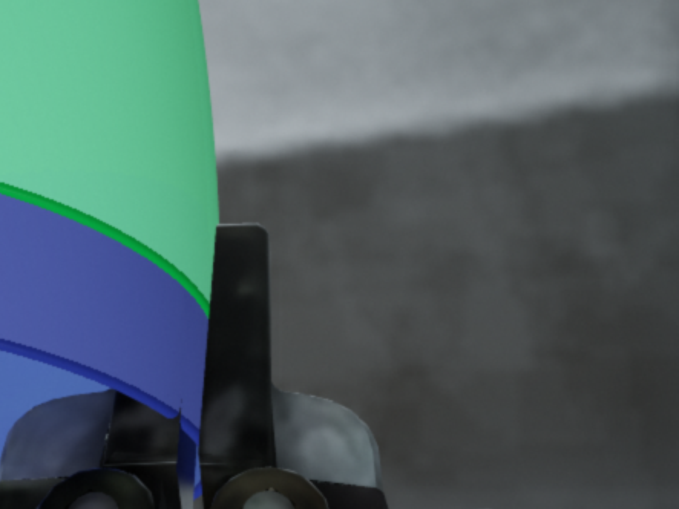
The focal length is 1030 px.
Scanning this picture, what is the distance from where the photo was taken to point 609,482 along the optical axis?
445mm

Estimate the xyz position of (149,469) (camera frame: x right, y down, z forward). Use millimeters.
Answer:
(-20, 22, 107)

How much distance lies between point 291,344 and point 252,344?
0.243 m

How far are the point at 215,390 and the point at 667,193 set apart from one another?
186 mm

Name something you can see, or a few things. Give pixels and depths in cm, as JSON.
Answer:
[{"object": "green cup", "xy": [78, 42], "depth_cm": 11.6}]

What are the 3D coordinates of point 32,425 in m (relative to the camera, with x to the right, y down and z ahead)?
(-0.033, 0.018, 0.111)

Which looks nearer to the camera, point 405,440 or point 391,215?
point 391,215

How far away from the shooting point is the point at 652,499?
458mm

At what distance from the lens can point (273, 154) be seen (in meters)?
0.264

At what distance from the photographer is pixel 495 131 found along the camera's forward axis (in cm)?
25.0

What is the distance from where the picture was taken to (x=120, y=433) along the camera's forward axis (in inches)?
4.24

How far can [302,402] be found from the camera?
11.5cm

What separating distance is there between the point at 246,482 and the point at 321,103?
0.513 ft

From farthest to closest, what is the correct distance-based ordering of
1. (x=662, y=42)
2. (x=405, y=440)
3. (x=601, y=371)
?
(x=405, y=440) > (x=601, y=371) > (x=662, y=42)

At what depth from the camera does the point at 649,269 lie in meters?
0.299

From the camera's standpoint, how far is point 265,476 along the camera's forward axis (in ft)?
0.332

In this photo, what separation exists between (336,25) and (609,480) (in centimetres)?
28.7

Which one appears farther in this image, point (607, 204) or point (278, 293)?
point (278, 293)
